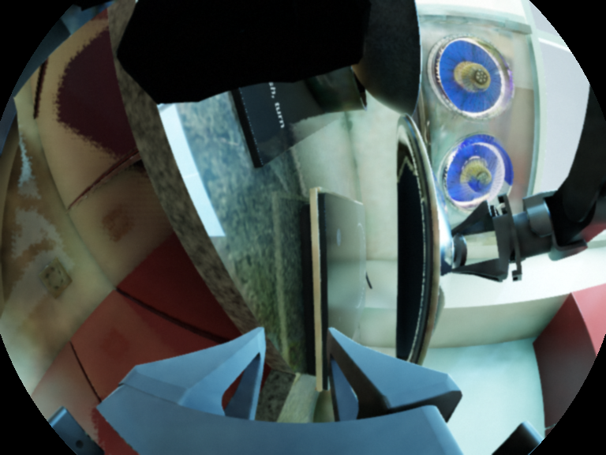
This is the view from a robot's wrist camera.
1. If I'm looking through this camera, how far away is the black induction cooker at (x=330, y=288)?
0.254 metres
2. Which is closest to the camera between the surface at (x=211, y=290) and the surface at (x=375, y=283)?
the surface at (x=211, y=290)
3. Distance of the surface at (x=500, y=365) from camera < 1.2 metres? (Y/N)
Y
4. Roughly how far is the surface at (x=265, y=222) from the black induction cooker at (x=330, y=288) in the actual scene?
0.117 metres
